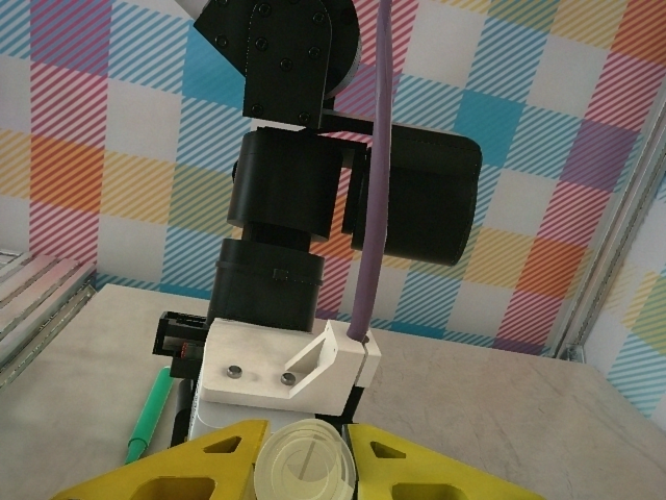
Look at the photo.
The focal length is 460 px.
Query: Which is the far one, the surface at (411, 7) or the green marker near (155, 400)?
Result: The surface at (411, 7).
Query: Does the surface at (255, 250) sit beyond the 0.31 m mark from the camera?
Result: No.
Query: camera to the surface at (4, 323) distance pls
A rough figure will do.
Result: Around 48 cm.
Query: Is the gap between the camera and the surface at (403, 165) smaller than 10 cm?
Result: No.
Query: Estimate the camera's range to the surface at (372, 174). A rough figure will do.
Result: Around 15 cm.
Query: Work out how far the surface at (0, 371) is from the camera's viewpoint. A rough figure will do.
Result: Around 44 cm.
